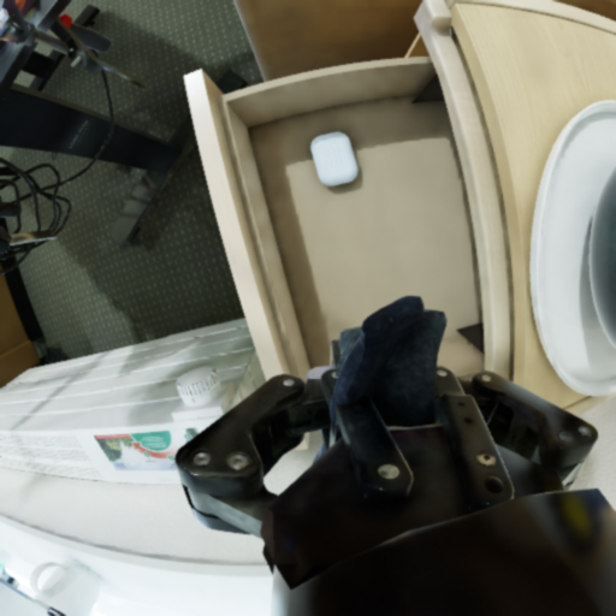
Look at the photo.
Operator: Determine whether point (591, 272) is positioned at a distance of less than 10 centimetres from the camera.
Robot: no
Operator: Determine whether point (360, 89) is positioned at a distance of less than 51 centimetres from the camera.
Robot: yes
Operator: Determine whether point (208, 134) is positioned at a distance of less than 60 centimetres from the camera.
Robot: yes
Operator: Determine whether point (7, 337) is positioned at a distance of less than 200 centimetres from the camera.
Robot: yes
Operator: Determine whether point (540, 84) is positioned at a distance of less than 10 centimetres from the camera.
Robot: no
